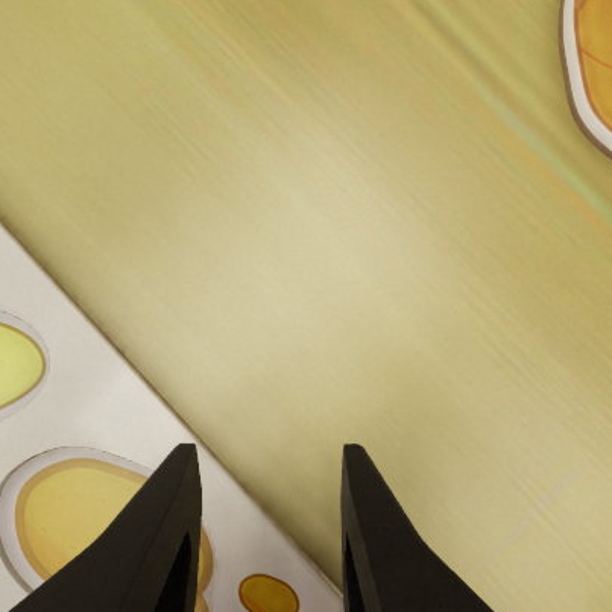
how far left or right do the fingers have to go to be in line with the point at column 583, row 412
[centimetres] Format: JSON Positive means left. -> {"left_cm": -7.8}
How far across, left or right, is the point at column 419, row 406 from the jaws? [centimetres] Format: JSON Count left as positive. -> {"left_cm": -3.6}
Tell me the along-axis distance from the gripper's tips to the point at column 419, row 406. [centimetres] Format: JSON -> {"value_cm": 5.4}
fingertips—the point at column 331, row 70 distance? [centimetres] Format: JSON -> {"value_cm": 11.5}
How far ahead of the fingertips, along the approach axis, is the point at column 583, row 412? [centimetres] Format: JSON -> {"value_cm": 5.3}
